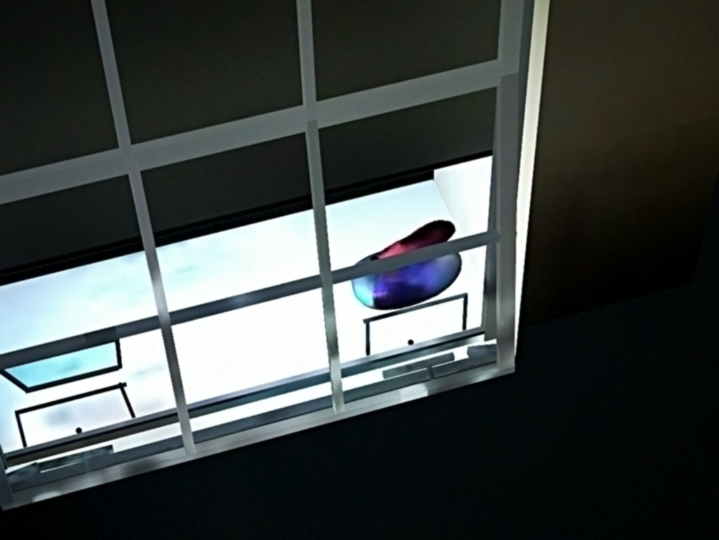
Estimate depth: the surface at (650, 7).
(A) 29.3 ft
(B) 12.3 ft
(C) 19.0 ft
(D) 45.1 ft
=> (B)
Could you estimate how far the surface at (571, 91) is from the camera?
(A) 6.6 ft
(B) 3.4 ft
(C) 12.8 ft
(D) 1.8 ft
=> (C)
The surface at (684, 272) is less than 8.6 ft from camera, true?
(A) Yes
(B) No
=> (B)
